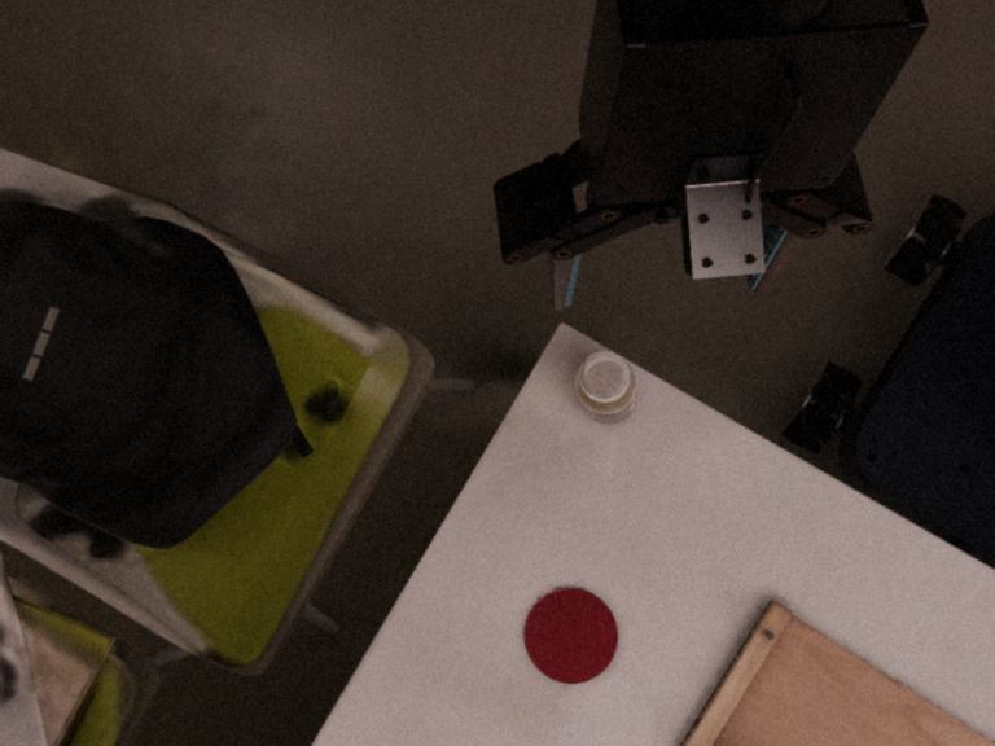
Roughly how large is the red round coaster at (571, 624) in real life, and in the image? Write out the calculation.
Real size ≈ 9.1 cm
Edge pixels: (571, 587), (571, 683)
Apparent size = 683 - 587 = 96 px
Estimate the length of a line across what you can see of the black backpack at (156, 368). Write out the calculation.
Real size ≈ 40.5 cm
Edge pixels: (156, 219), (156, 548)
Apparent size = 548 - 219 = 329 px
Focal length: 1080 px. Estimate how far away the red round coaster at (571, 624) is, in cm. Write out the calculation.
Depth = focal length · real size / apparent size = 1080 · 9.1 / 96 = 102.4 cm
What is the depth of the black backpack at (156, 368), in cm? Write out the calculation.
Depth = focal length · real size / apparent size = 1080 · 40.5 / 329 = 132.9 cm
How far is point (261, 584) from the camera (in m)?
1.386
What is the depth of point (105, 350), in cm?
123.9
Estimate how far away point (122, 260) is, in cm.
126.2
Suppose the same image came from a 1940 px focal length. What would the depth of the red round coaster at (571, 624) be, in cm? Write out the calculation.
Depth = focal length · real size / apparent size = 1940 · 9.1 / 96 = 183.9 cm
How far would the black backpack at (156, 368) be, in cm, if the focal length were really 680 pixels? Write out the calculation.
Depth = focal length · real size / apparent size = 680 · 40.5 / 329 = 83.7 cm
